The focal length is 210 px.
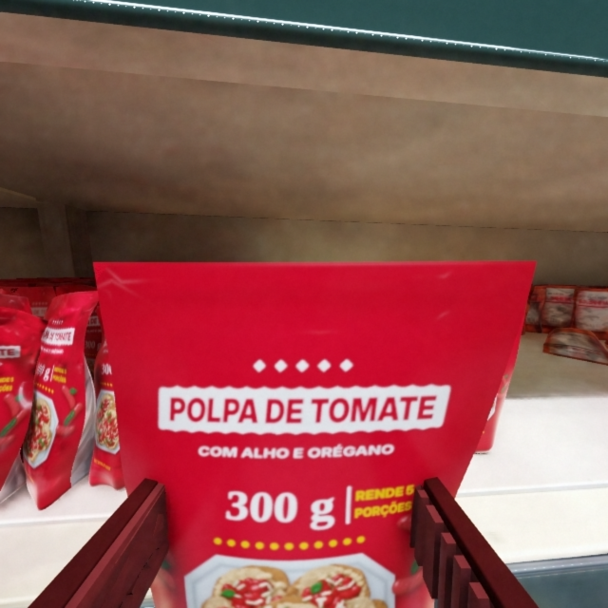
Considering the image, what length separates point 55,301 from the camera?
226 mm

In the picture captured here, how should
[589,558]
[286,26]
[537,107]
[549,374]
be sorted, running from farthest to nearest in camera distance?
[549,374], [537,107], [589,558], [286,26]

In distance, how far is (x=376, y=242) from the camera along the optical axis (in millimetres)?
818

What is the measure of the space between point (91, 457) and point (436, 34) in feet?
1.476

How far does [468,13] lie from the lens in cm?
13.5

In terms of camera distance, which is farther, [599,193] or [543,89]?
[599,193]

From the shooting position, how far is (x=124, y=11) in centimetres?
11.9

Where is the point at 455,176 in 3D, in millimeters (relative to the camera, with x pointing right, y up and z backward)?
(303, 256, -417)

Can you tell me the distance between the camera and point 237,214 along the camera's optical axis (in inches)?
28.68

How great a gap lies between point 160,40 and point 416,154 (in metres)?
0.356

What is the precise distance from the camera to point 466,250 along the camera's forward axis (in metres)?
0.851

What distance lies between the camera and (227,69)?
0.521 feet

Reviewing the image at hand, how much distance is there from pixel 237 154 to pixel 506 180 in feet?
1.755

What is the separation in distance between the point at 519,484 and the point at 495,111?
16.30 inches

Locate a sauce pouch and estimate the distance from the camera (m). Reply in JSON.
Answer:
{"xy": [554, 306], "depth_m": 0.759}

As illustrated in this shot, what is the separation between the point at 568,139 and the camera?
0.299 metres

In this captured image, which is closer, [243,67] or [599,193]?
[243,67]

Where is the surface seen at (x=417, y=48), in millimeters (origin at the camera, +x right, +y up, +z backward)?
(73, 164, -134)

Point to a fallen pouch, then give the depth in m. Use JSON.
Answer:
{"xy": [579, 345], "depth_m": 0.563}
